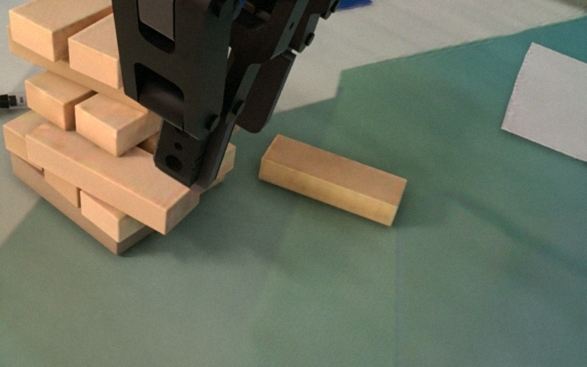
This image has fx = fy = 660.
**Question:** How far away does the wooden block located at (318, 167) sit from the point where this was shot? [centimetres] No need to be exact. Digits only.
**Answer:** 35

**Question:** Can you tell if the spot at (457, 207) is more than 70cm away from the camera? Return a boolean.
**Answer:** False

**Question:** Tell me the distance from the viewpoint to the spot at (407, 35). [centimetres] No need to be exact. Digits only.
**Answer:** 51

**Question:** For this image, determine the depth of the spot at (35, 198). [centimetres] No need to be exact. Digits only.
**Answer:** 32

